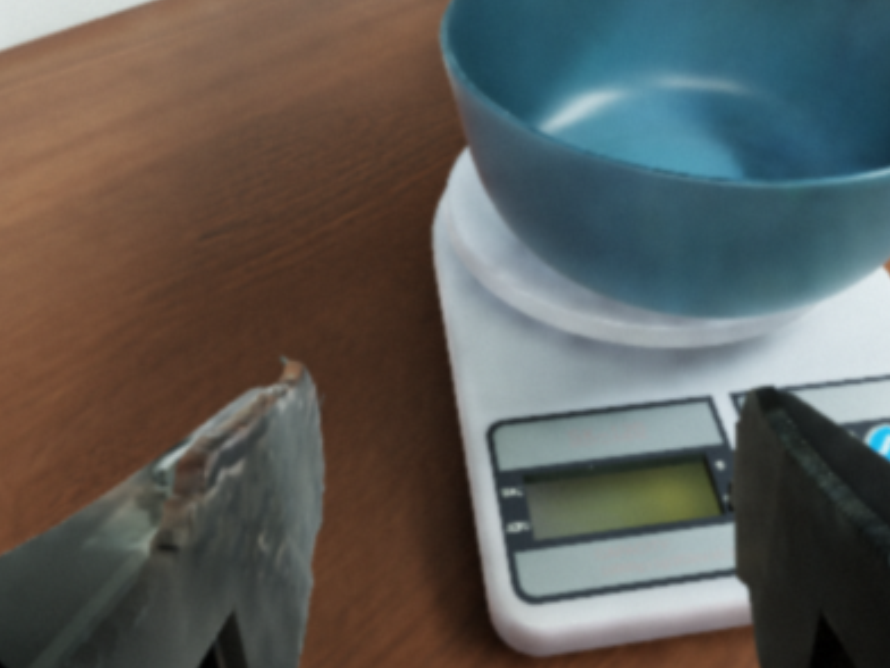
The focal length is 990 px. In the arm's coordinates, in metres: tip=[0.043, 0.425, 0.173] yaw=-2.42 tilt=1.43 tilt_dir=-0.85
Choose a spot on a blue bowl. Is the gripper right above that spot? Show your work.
Blue bowl: pixel (752, 117)
Spot straight below the gripper: below the picture
Offset right in the picture: about 0.090 m
Offset up in the picture: about 0.259 m
Picture right, in the arm's axes = (cos(yaw), sin(yaw)) = (cos(-2.42), sin(-2.42)) = (-0.751, -0.661)
Picture up, in the arm's axes = (-sin(yaw), cos(yaw)) = (0.661, -0.751)
Move = offset right * picture right + offset up * picture up = 0.090 * (-0.751, -0.661) + 0.259 * (0.661, -0.751) = (0.104, -0.254) m
New position = tip + move = (0.043, 0.425) + (0.104, -0.254) = (0.147, 0.171) m
Length of the move = sqrt(0.104^2 + (-0.254)^2) = 0.274 m
Lined up (within 0.02 m)? 0.274 >= 0.02, so no
